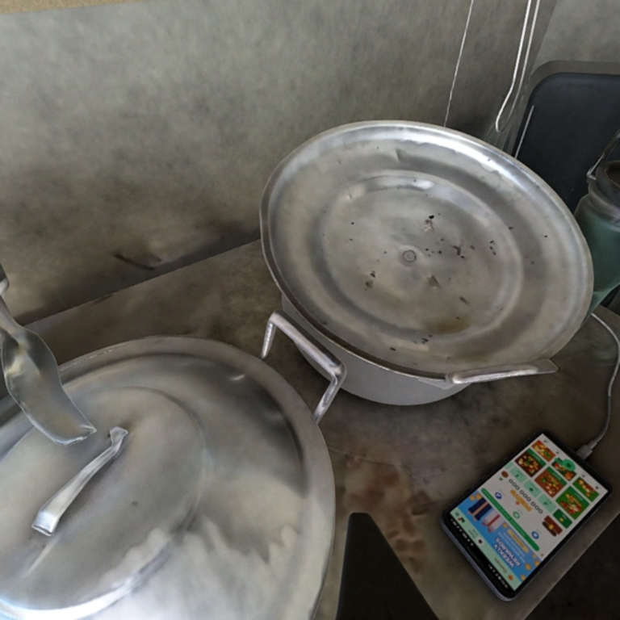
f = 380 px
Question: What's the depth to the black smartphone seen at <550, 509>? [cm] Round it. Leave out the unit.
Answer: 36

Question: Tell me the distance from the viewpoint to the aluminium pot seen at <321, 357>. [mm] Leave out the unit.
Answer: 273

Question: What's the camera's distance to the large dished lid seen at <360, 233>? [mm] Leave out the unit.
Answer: 438

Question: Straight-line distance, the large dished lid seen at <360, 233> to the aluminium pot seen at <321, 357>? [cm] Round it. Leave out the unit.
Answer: 21

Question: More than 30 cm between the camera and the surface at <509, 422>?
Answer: yes

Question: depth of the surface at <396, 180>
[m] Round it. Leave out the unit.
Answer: 0.47

